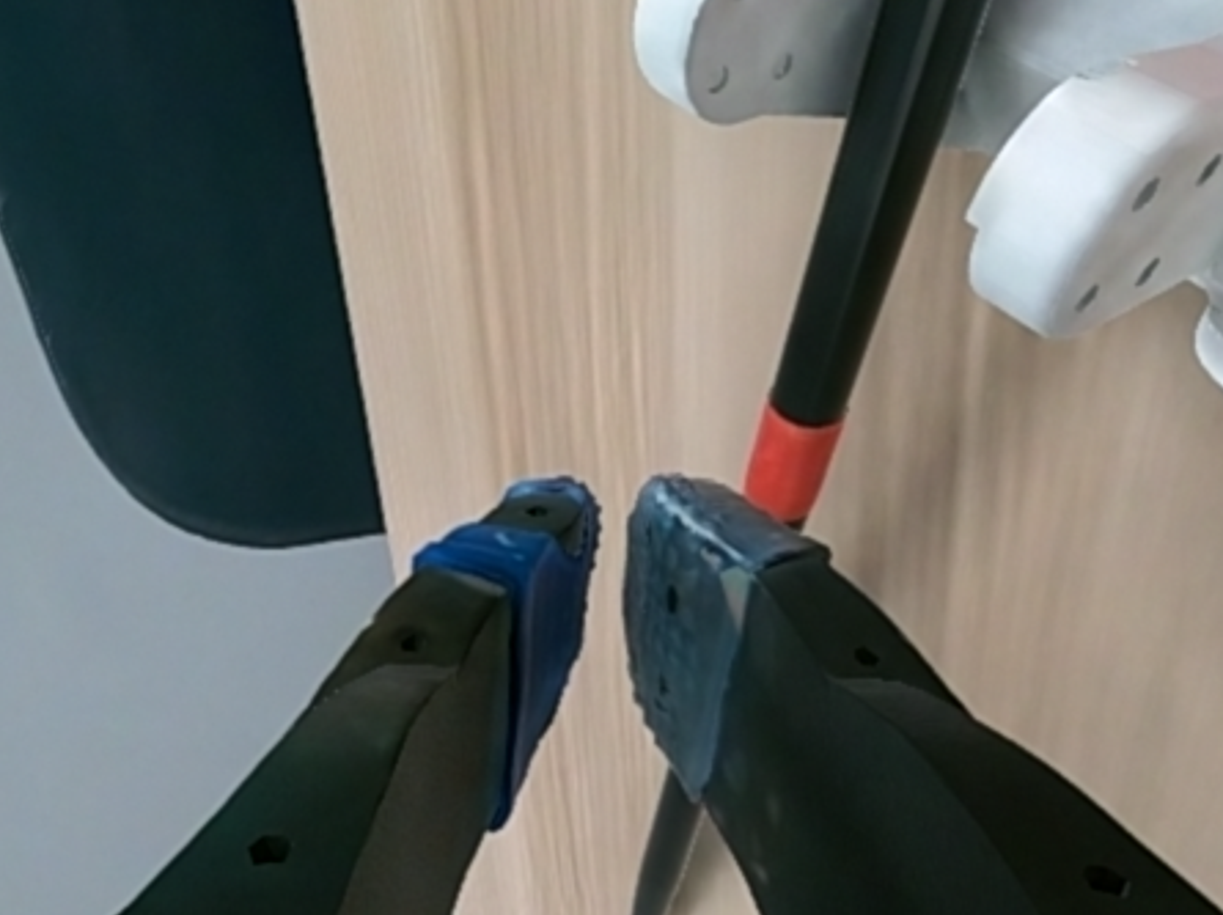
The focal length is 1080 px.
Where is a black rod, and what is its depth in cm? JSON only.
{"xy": [845, 270], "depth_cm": 13.9}
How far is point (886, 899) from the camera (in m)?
0.07
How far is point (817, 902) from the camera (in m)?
0.08
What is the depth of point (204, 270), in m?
0.39
